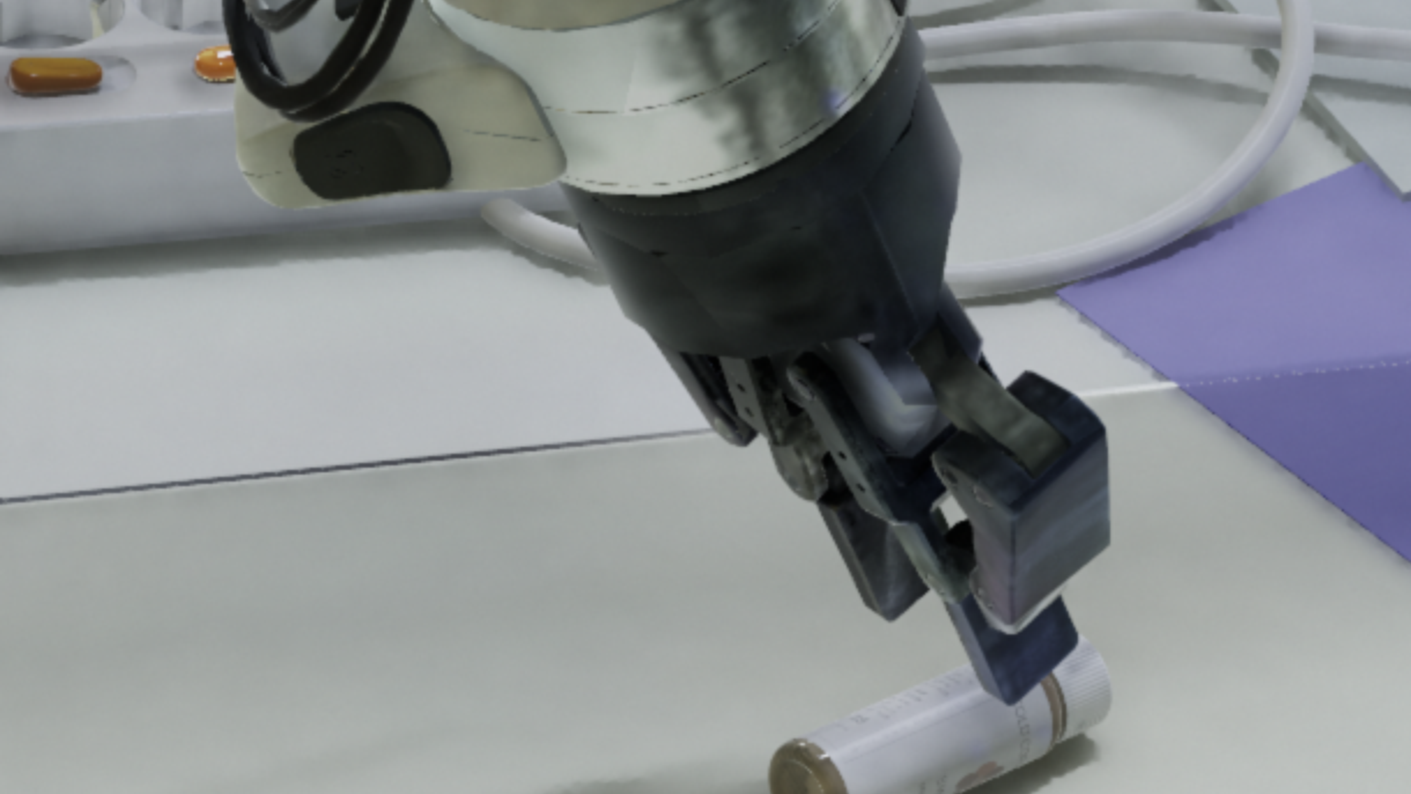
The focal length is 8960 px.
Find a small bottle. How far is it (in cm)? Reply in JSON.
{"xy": [912, 758], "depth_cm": 183.5}
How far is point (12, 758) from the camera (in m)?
1.851
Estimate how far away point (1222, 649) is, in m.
1.911
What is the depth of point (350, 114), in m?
1.686
